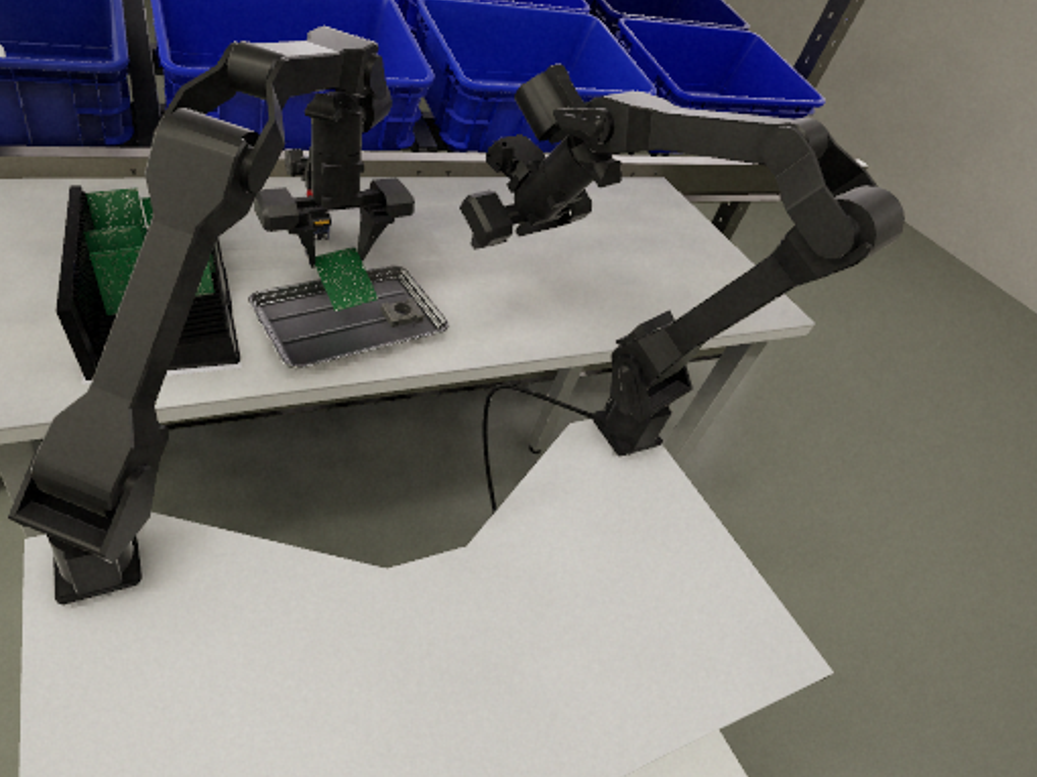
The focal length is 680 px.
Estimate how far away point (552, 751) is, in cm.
55.4
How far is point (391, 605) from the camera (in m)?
0.618
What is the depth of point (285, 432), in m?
1.818
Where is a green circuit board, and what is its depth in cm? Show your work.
Position in the image: (352, 283)
Endpoints: (334, 252), (356, 305)
Apparent size = sqrt((356 - 334)^2 + (305 - 252)^2) = 57 px
Real size ≈ 7.7 cm
Depth = focal length * real size / apparent size = 680 * 7.7 / 57 = 91.9 cm
